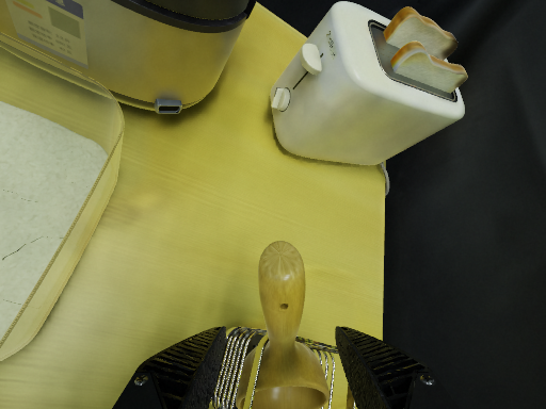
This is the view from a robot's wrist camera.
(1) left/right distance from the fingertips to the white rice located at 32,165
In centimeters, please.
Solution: 21.0 centimeters left
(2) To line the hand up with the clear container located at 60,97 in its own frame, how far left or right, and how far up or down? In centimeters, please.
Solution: 17.6 centimeters left; 15.2 centimeters up
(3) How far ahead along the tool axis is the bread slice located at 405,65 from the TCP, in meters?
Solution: 0.180 meters
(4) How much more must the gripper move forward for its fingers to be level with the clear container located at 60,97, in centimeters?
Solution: 7.7 centimeters
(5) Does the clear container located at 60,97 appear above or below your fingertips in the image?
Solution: above
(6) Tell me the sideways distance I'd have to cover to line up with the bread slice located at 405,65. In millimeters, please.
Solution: 148 millimeters right
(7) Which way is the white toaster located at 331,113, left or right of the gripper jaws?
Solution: right
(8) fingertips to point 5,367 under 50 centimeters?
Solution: yes
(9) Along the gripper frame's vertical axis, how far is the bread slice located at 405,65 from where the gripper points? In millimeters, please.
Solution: 212 millimeters up
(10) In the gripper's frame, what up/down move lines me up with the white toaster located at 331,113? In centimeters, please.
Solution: 16.0 centimeters up
